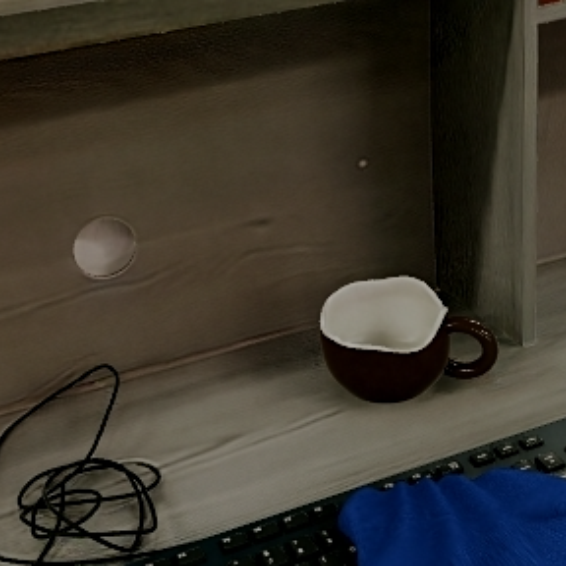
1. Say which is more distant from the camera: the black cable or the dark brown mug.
the dark brown mug
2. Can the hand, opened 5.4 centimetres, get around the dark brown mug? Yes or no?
no
